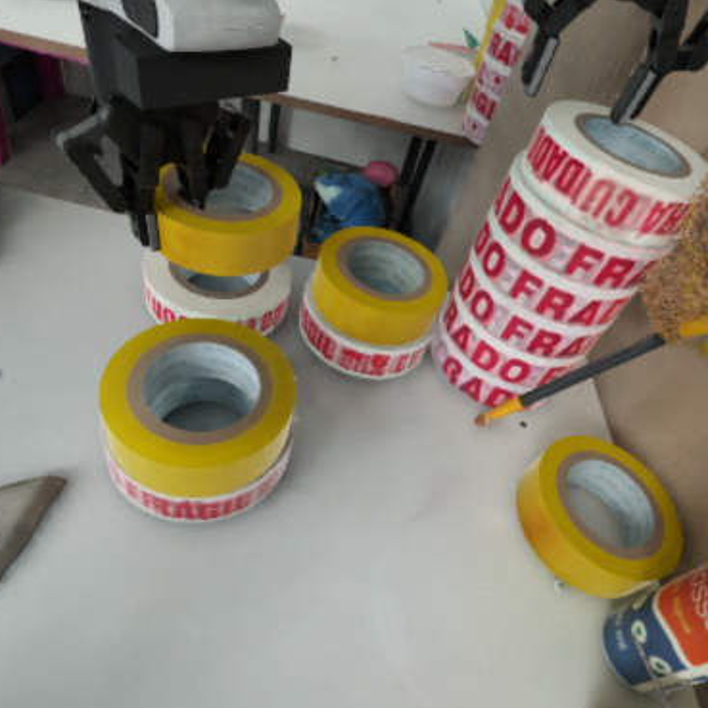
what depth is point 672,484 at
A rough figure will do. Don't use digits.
Forty-four centimetres.
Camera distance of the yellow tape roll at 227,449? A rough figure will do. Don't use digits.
Thirty-three centimetres.
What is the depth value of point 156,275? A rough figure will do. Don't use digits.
Forty-seven centimetres.
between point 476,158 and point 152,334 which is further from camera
Point 476,158.
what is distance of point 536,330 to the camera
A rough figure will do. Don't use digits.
Forty-three centimetres.
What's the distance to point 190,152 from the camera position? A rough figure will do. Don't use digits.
Thirty-six centimetres.
